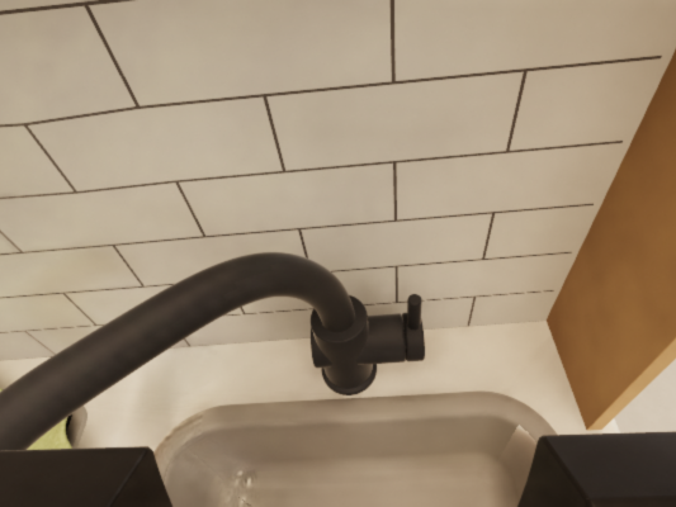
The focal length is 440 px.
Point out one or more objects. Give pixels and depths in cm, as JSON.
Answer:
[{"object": "tap lever", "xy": [414, 349], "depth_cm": 24.9}]

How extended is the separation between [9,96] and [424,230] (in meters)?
0.18

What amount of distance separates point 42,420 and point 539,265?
242 mm

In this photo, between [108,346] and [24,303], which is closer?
[108,346]

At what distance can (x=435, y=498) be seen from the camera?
292mm

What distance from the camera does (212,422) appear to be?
0.28 metres

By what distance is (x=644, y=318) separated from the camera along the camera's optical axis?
0.19m

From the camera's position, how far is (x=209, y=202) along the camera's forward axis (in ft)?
0.70

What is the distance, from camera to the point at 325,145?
0.19 metres

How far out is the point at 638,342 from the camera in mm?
194

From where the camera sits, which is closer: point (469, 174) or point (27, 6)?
point (27, 6)

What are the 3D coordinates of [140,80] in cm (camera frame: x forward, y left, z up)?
(16.6, 7.3, 6.4)

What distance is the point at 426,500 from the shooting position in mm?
292

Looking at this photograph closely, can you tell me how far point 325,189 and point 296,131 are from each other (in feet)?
0.11

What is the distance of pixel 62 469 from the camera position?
4.6 cm

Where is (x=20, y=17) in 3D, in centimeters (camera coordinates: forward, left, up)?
(14.9, 10.4, 7.8)

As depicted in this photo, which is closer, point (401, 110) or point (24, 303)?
point (401, 110)

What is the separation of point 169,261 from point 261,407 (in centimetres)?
10.8
